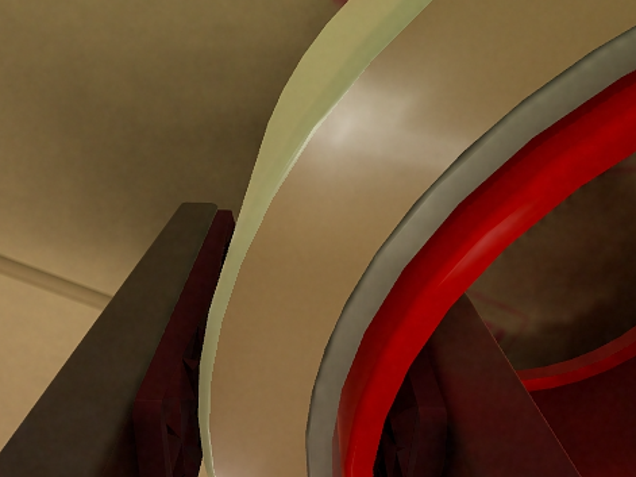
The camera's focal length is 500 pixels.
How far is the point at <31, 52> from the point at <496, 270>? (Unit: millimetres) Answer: Just about 101 millimetres.
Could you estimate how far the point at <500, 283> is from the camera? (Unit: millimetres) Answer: 111 millimetres, roughly.
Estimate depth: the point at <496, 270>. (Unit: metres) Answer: 0.110 metres from the camera.
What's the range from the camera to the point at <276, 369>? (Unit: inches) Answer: Around 1.6 inches.
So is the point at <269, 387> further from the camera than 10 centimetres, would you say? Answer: No.
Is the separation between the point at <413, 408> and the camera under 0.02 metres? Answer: No.
